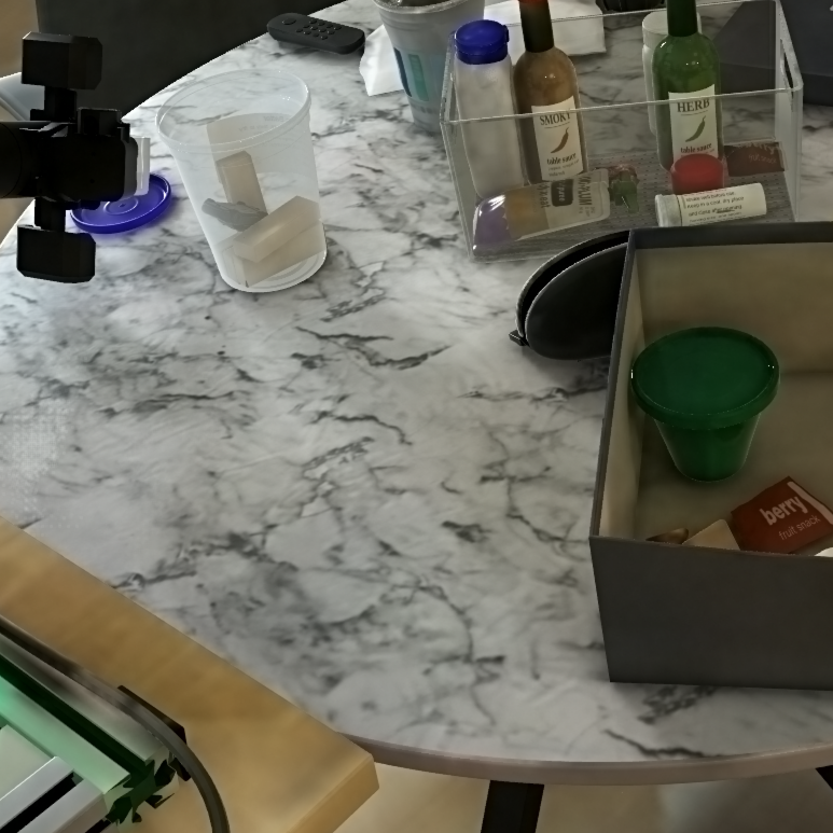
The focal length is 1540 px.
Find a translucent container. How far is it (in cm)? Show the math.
Position in the image: (220, 151)
Edge pixels: (228, 71), (251, 291)
Size in the image = sqrt((251 - 228)**2 + (291 - 71)**2) = 221 px
Real size ~ 16.8 cm
Depth = focal length * real size / size in the image = 1540 * 16.8 / 221 = 117.1 cm
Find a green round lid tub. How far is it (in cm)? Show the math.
Position in the image: (711, 364)
Edge pixels: (632, 365), (757, 423)
Size in the image = sqrt((757 - 632)**2 + (423 - 365)**2) = 138 px
Real size ~ 8.2 cm
Depth = focal length * real size / size in the image = 1540 * 8.2 / 138 = 91.5 cm
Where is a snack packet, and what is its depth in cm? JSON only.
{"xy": [779, 517], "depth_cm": 90.5}
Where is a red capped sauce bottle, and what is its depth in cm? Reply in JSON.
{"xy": [549, 82], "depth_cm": 116.3}
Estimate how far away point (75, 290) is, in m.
1.219
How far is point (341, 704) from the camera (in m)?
0.849
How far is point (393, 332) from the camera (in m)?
1.117
